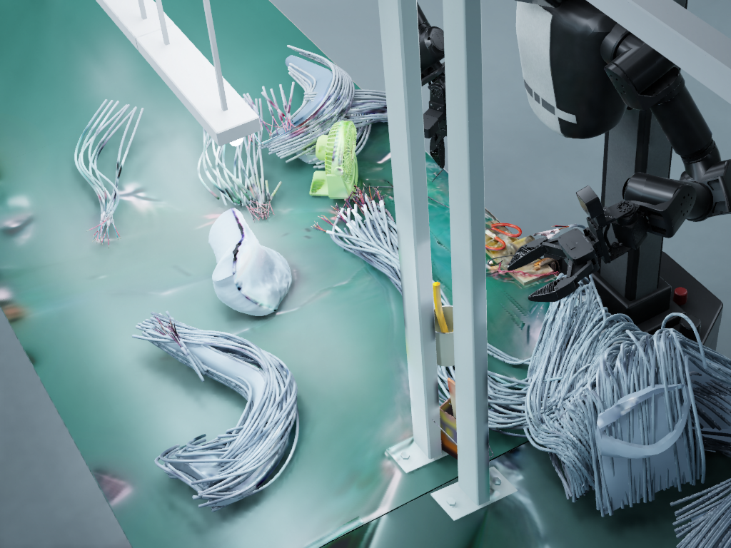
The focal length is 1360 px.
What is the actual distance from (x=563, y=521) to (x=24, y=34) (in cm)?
226.6

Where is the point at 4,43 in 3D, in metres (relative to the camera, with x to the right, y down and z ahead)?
(-1.039, -0.663, 3.925)

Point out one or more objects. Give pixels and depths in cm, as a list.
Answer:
- white upright posts [472,380]: 236.6 cm
- white bag [251,272]: 298.6 cm
- piled grey cables [677,379]: 251.6 cm

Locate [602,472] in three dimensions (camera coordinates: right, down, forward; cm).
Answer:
(43.5, 36.5, 250.5)

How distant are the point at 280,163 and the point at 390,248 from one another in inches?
18.50

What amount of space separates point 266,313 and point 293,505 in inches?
20.77

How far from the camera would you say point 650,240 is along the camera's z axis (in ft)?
11.160

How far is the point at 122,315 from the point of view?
3.059 m

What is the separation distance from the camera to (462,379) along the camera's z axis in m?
2.397

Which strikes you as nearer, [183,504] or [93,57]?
[183,504]

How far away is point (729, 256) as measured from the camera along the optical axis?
4.200 metres

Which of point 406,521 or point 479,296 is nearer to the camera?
point 479,296

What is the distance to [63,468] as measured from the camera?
12.351 feet

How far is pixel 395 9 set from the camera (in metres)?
1.984

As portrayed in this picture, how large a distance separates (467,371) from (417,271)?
0.643 ft

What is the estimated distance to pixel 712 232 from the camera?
14.065 ft

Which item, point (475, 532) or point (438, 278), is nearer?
point (475, 532)

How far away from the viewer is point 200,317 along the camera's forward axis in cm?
303.7
